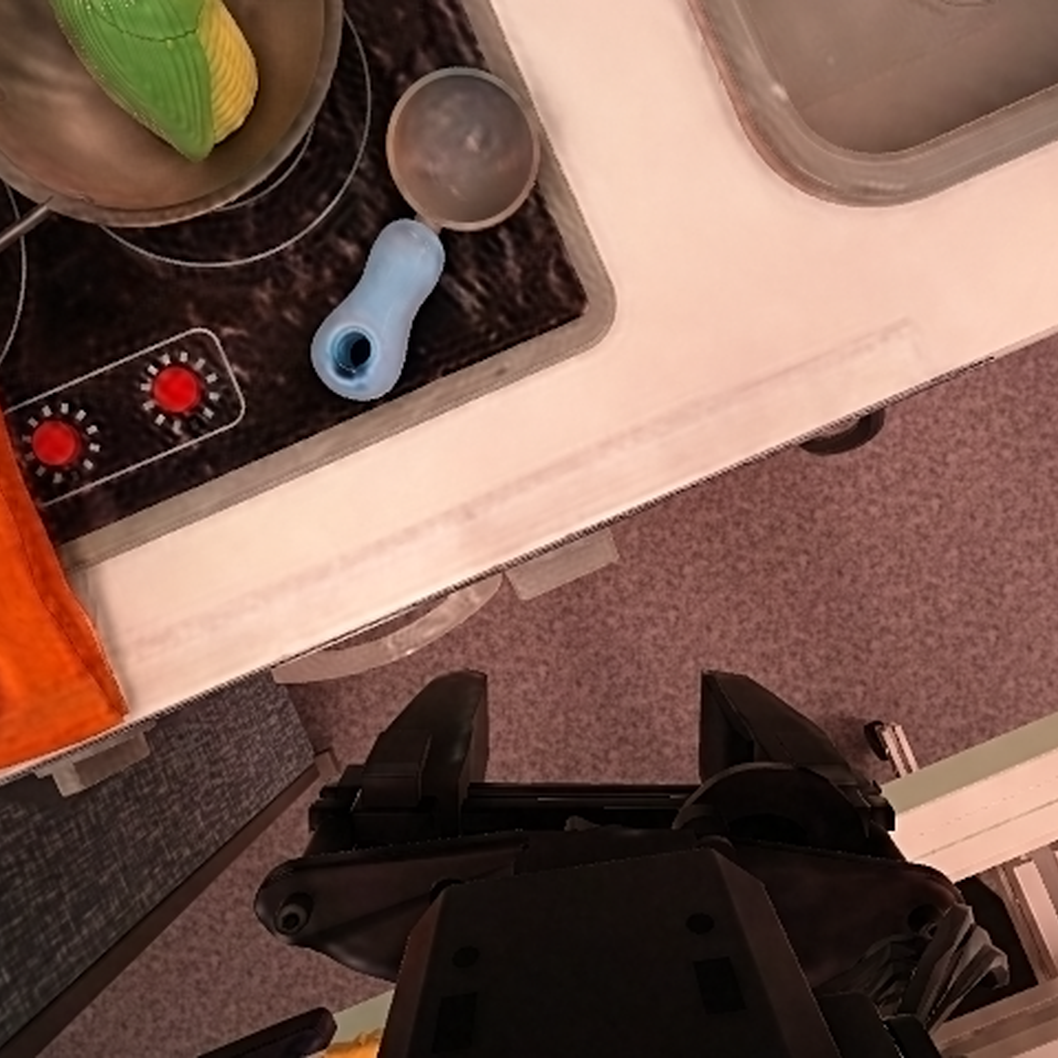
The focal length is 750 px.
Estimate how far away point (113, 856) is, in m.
0.50
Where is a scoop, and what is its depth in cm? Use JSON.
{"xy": [481, 173], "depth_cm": 20.1}
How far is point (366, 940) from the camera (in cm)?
10.8
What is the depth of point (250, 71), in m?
0.20
